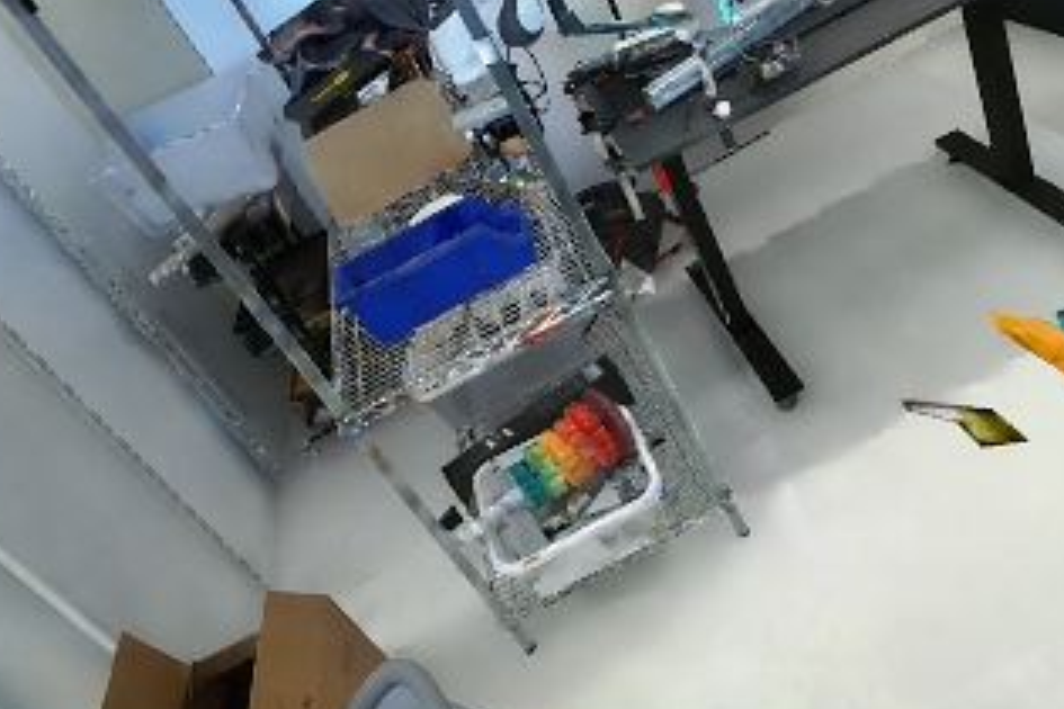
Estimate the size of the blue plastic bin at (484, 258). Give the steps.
Real span ≈ 36.4 cm
Edge pixels: (351, 310), (524, 216)
Span in the image = √((524 − 351)² + (310 − 216)²) = 197 px
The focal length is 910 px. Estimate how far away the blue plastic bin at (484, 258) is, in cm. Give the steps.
Distance from the camera = focal length × real span ÷ span in the image = 910 × 36.4 ÷ 197 = 168.1 cm
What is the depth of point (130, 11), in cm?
249.5
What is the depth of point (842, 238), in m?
2.47
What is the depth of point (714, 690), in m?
1.64
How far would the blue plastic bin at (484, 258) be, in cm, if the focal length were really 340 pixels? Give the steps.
Distance from the camera = focal length × real span ÷ span in the image = 340 × 36.4 ÷ 197 = 62.8 cm
